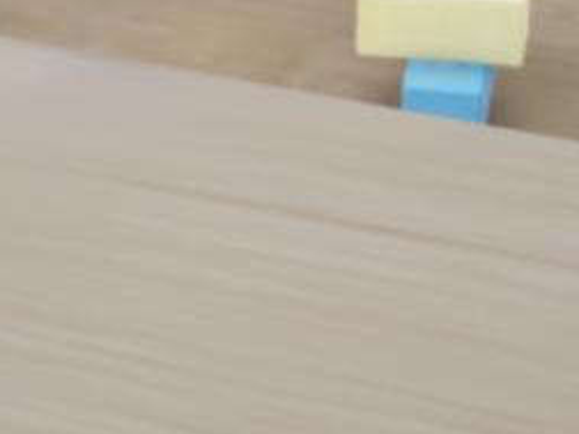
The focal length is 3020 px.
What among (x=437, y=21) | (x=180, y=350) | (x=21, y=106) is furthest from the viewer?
(x=437, y=21)

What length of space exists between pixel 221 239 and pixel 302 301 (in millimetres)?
37

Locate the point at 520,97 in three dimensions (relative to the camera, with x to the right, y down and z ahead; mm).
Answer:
(89, -46, 1163)

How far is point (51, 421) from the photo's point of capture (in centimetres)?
78.7

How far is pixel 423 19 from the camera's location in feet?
3.670

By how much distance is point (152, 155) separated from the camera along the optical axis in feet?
2.923

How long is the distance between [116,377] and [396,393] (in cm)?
7.4

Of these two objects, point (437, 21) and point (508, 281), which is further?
point (437, 21)

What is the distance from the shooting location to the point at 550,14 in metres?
1.214

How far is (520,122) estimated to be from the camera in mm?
1148

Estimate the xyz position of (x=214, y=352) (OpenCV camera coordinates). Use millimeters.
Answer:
(-20, 36, 811)

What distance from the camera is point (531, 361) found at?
0.808 m

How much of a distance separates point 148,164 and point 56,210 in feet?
0.114

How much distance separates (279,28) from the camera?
1.206 m

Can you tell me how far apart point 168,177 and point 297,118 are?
49 millimetres

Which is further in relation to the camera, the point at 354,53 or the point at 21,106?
the point at 354,53

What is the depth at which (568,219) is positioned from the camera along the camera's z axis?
0.863 meters
